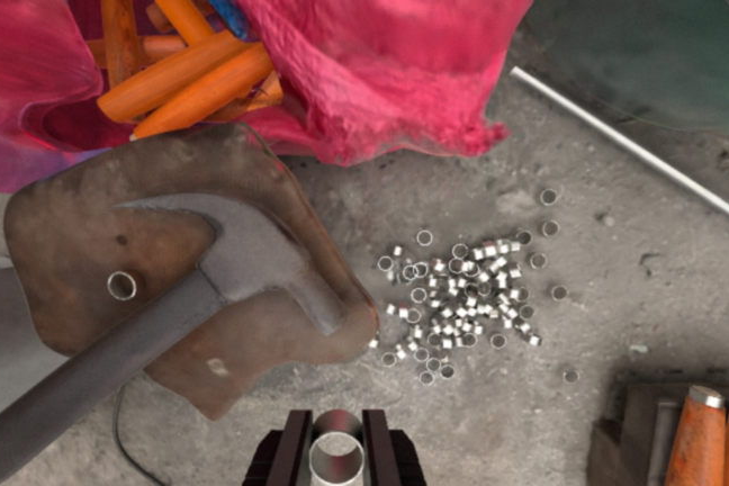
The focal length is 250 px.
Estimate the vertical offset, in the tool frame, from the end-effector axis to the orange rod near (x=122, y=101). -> Up: 7.2 inches.
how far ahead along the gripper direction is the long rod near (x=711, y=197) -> 7.8 inches.
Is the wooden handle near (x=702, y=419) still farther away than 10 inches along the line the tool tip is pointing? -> No.
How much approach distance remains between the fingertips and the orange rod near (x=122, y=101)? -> 6.7 inches.
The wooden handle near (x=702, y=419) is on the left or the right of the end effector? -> Right.
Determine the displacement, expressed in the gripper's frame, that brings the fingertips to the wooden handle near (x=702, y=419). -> Right: 12.1 inches, down: 3.8 inches, forward: 5.4 inches.
